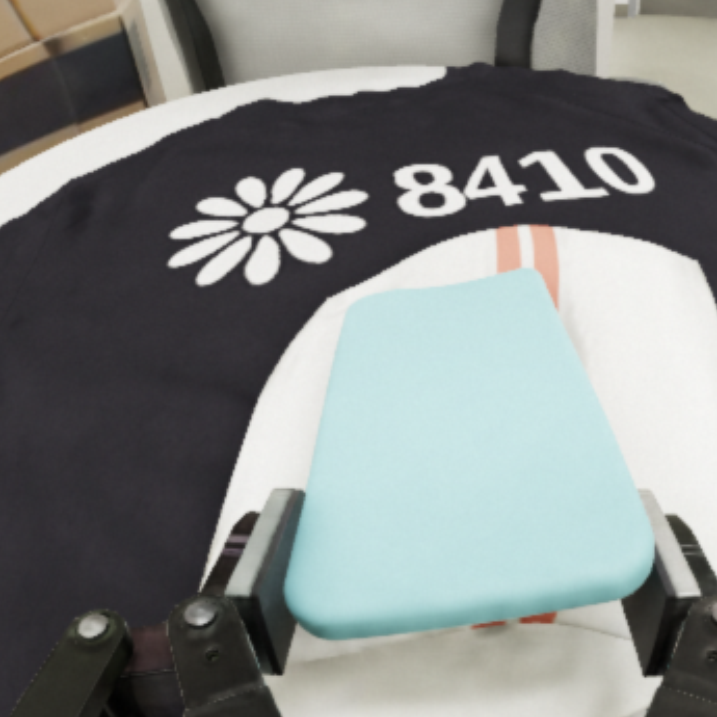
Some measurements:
(1) How far does the point at (356, 572) lie from the point of view of this shot?
Solution: 105 millimeters
(2) How far is the point at (697, 506) from where the picture was taken?
Solution: 147 millimeters
(3) Determine whether the point at (591, 483) or the point at (441, 271) is closer to the camera.
Solution: the point at (591, 483)
(4) How far does the point at (192, 383) lie from the point of view of this shot?
Solution: 234 millimeters
(5) Compute the norm of the vector from the point at (28, 618) to the teal phone located at (412, 499).
Solution: 150 millimeters
